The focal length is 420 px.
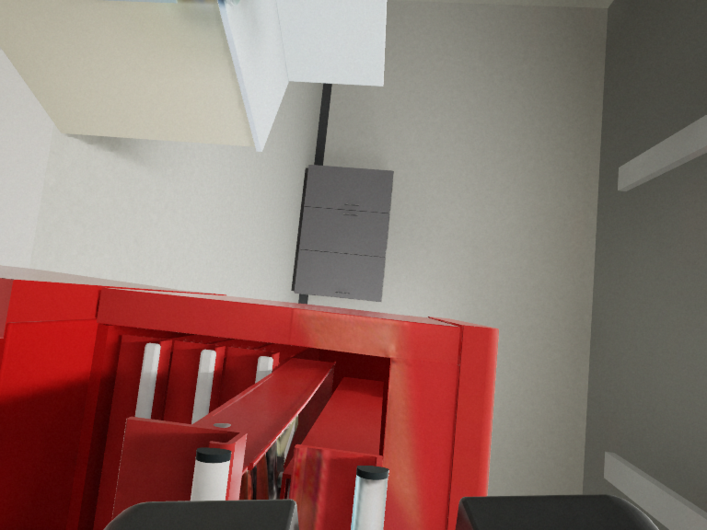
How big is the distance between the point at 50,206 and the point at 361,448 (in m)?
1.344

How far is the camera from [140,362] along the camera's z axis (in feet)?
1.106

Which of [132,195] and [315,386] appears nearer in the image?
[315,386]

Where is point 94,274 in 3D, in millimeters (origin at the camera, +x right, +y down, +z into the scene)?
(-857, 32, 1402)

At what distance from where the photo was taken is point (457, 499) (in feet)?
0.965

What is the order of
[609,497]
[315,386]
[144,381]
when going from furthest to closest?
[144,381] > [315,386] > [609,497]

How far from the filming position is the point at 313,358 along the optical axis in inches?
21.26

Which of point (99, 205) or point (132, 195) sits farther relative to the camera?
point (132, 195)

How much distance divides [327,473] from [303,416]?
0.207 m

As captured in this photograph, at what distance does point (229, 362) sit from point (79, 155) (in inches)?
50.20

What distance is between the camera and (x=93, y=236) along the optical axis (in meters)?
1.381

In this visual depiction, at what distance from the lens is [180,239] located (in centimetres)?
194.7

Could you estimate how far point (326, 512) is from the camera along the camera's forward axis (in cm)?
15.4

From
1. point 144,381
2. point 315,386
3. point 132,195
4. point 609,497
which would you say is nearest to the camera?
point 609,497

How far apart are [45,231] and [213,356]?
117.0 centimetres

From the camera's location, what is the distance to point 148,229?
168.6cm

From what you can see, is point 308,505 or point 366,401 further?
point 366,401

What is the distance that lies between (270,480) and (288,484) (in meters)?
0.118

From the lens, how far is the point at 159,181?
173.1cm

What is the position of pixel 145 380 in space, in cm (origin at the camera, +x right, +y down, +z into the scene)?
(-15.5, 8.6, 31.7)

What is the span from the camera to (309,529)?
15.4cm

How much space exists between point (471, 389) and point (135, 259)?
63.37 inches

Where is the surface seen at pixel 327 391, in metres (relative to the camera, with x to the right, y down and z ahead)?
(-0.022, 0.106, 0.355)
